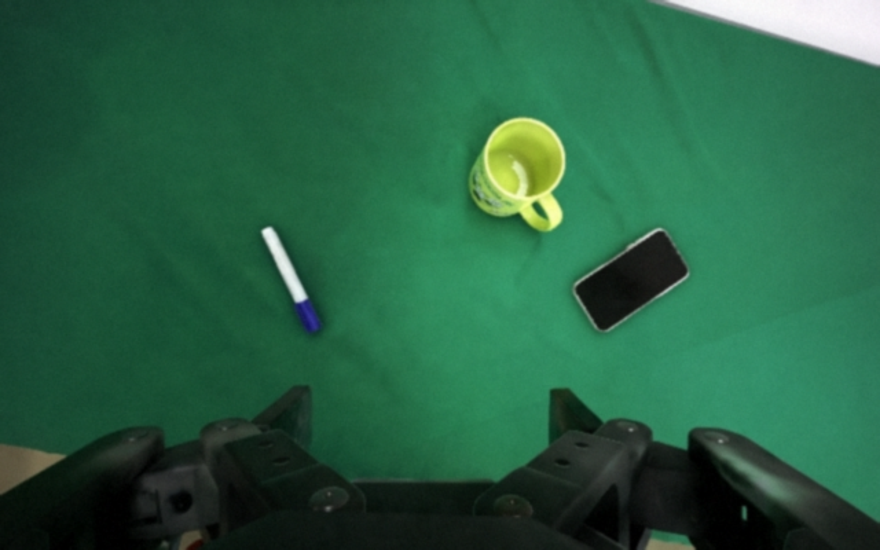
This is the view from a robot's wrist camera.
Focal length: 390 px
How far above or below the gripper's pointing line is the white marker at (271, 245) in the wrist camera image? Measure in mm. -> up: 80 millimeters
How far is the yellow green mug laterally from where the fingertips are? Measure in mm. -> right: 117 millimeters
Left or right: which way must the jaws travel to line up with the surface at (341, 230)? -> left
What distance is the surface at (406, 367) from the robot's fingertips? Measure in mm. -> 325 millimeters
Can you see if the white marker at (271, 245) is left of the fingertips? Reply YES or NO. -> YES
What is the fingertip distance to the surface at (535, 198)? Measure in mm. -> 296 millimeters
